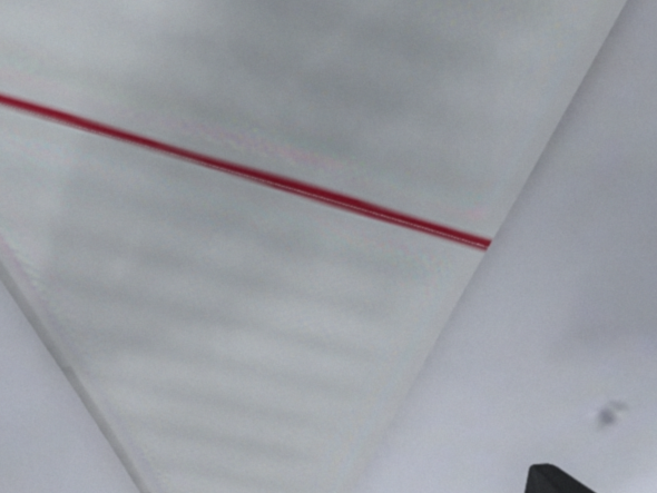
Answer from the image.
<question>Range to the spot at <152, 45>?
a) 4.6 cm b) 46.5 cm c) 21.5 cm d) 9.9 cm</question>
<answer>d)</answer>
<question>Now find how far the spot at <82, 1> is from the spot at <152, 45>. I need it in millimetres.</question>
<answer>10 mm</answer>
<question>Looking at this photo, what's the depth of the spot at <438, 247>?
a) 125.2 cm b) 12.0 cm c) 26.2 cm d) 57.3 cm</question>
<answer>b)</answer>
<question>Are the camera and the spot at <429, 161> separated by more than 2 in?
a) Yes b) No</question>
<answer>a)</answer>
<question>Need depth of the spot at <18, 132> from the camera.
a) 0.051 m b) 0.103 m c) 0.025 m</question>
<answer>b)</answer>
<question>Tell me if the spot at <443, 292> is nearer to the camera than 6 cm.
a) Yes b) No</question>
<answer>b)</answer>
